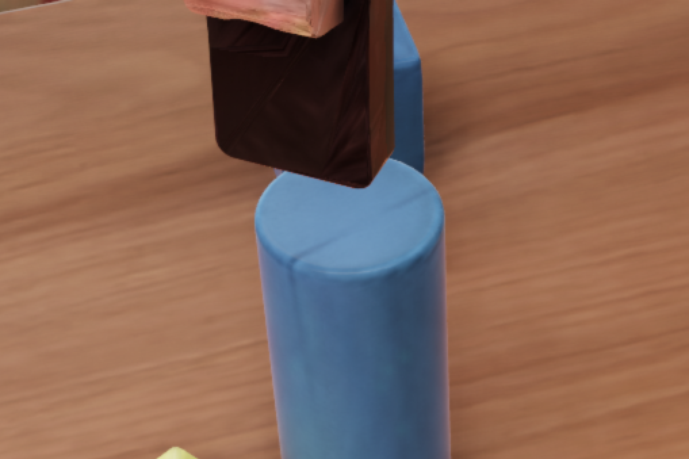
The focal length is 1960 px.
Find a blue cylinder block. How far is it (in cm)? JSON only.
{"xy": [345, 301], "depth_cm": 29.8}
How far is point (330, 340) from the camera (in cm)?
30.5
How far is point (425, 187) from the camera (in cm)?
30.7
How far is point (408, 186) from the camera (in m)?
0.308
